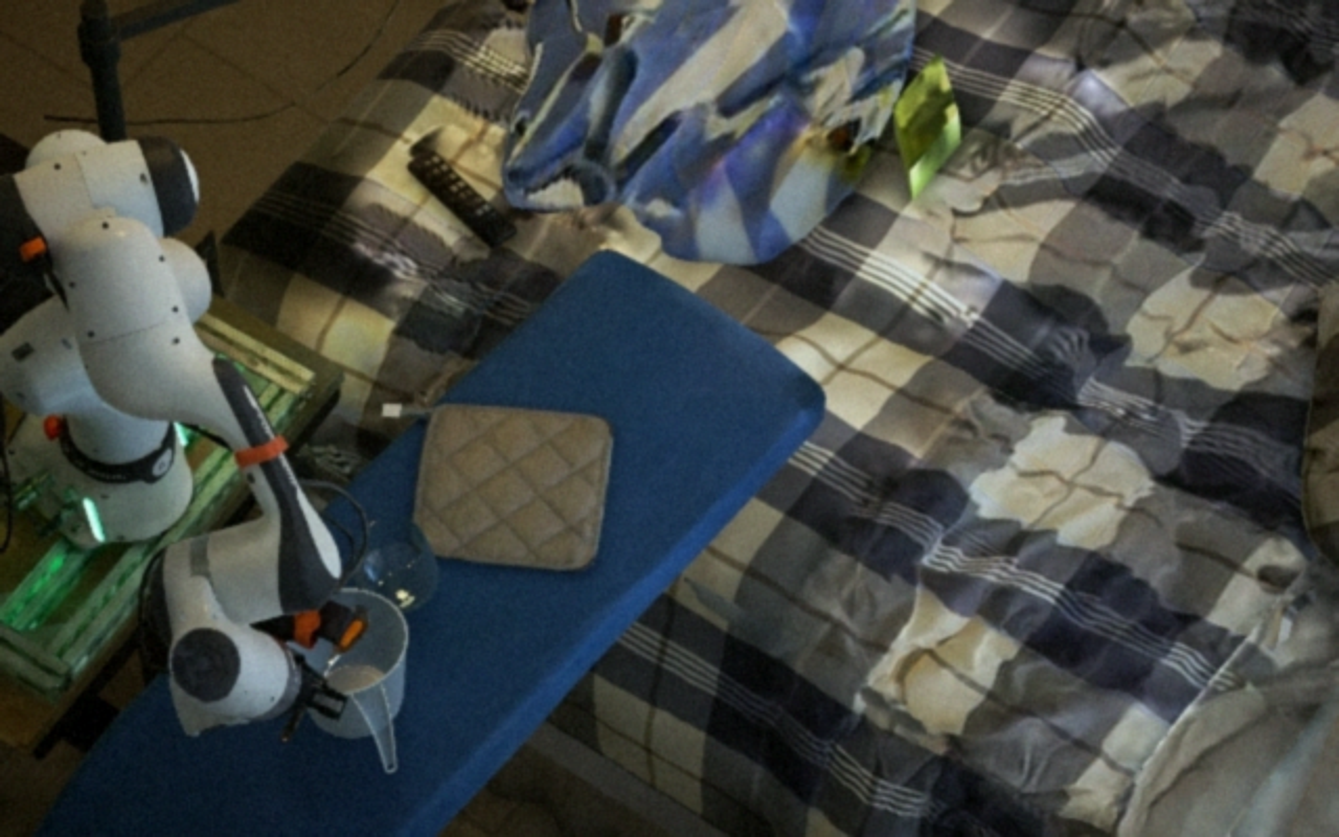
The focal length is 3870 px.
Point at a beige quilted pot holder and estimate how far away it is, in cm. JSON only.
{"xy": [519, 478], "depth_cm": 436.9}
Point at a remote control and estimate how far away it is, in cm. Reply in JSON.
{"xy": [467, 199], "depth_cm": 474.5}
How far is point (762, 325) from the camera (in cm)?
471.2
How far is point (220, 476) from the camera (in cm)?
443.4
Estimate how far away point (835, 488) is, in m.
4.560
